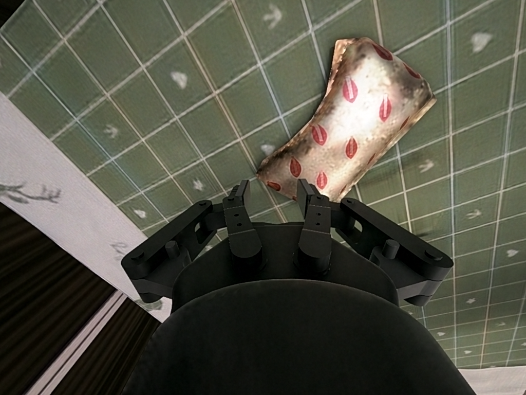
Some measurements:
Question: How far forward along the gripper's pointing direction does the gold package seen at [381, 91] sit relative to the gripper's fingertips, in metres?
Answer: Approximately 0.02 m.

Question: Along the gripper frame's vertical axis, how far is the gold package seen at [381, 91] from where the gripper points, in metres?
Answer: It's 0.08 m up in the gripper's frame.

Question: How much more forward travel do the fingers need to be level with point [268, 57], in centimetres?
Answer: Something like 5 cm.

